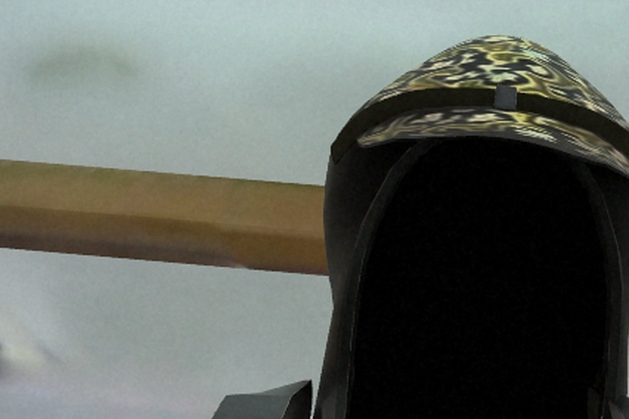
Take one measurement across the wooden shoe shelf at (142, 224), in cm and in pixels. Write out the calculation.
Physical size ≈ 3.2 cm
Edges: (140, 259), (147, 171)
Size in the image = √((147 − 140)² + (259 − 171)²) = 88 px
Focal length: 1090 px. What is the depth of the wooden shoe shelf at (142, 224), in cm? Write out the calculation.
Depth = focal length × physical size ÷ size in the image = 1090 × 3.2 ÷ 88 = 39.6 cm
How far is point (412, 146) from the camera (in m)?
0.25
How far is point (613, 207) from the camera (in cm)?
24.9
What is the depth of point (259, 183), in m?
0.39
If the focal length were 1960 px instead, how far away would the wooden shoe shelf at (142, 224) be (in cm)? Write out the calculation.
Depth = focal length × physical size ÷ size in the image = 1960 × 3.2 ÷ 88 = 71.3 cm
